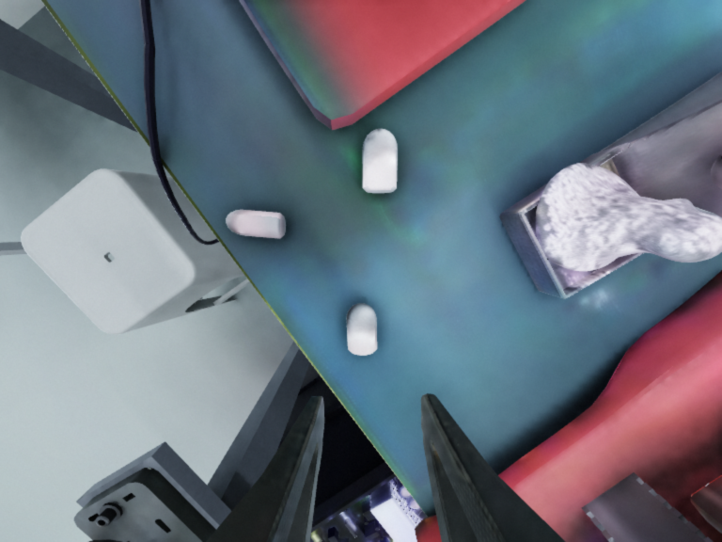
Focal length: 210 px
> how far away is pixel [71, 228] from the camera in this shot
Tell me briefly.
It's roughly 439 mm from the lens.
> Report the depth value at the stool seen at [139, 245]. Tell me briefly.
Around 447 mm.
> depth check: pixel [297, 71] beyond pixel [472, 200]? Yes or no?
no
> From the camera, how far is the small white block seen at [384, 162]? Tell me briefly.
It's about 122 mm away.
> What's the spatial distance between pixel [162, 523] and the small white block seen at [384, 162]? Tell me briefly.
About 314 mm.
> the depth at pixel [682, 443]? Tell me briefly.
Estimated at 148 mm.
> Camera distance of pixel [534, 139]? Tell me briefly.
About 134 mm from the camera.
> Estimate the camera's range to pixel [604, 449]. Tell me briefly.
The depth is 145 mm.
